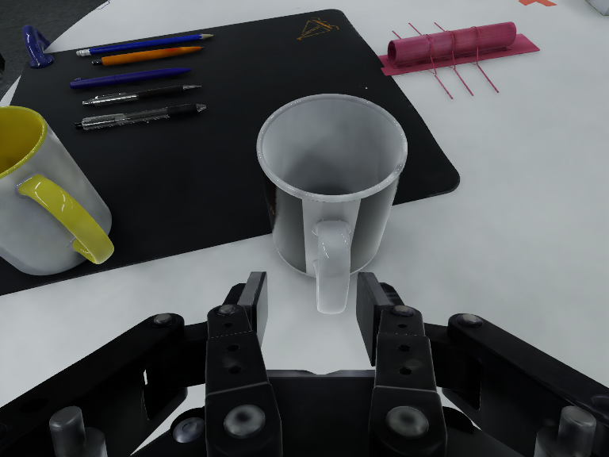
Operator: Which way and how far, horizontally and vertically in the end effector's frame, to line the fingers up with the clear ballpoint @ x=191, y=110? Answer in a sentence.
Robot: Aligning the claw with the clear ballpoint @ x=191, y=110 in gripper coordinates takes 5 inches left and 4 inches up.
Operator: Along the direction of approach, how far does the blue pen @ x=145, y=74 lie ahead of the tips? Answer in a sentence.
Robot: The approach-axis offset between the TCP and the blue pen @ x=145, y=74 is 12 inches.
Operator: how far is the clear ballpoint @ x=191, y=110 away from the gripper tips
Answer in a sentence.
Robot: Distance from the claw tips to the clear ballpoint is estimated at 12 inches.
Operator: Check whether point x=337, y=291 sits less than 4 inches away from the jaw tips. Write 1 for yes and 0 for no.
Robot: 1
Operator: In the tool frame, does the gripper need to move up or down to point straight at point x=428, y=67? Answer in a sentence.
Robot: For pointing at point x=428, y=67, the required vertical shift in the end effector's frame is up.
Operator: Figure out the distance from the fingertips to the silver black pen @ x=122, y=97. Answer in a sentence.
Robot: The separation between the fingertips and the silver black pen @ x=122, y=97 measures 14 inches.
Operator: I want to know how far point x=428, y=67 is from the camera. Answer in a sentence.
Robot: Point x=428, y=67 appears at a camera distance of 17 inches.
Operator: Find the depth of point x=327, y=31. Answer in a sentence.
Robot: The range from the camera to point x=327, y=31 is 20 inches.
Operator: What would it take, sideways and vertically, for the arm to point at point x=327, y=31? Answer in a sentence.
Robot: To aim the arm at point x=327, y=31, jog it 1 inch right and 8 inches up.
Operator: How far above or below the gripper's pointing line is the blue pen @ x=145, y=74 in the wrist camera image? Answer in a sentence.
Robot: On the wrist cam picture, the blue pen @ x=145, y=74 is away from where the fingers aim, vertically, by 6 inches up.
